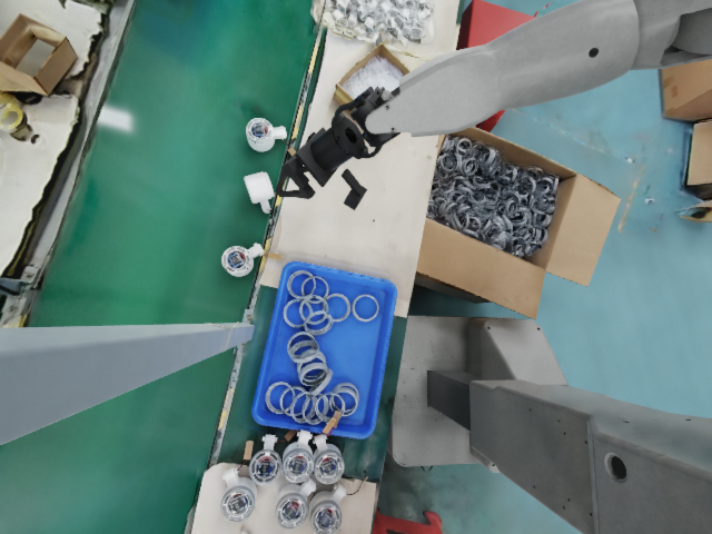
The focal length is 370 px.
Question: Distance of the grey metal post near (52, 372) from the lens?
A. 24.0cm
B. 12.6cm
C. 6.6cm
D. 46.0cm
Answer: B

Question: what depth is the spot at (330, 510) at
A. 68.9cm
B. 46.6cm
Answer: A

Question: Let me know the depth of the blue tray near (355, 343).
A. 78.8cm
B. 141.8cm
Answer: A

Question: Distance of the round module near (294, 512) from the lens?
A. 43.6cm
B. 67.5cm
C. 28.2cm
Answer: B

Question: Which one's nearer, the spot at (269, 279) or the spot at (652, 310)?
A. the spot at (269, 279)
B. the spot at (652, 310)
Answer: A

Question: Which is at less depth: the spot at (20, 442) or the spot at (433, 438)?
A. the spot at (20, 442)
B. the spot at (433, 438)
Answer: A

Question: Guess how far the white module near (258, 189) is from the lens.
A. 43.3cm
B. 75.0cm
Answer: B

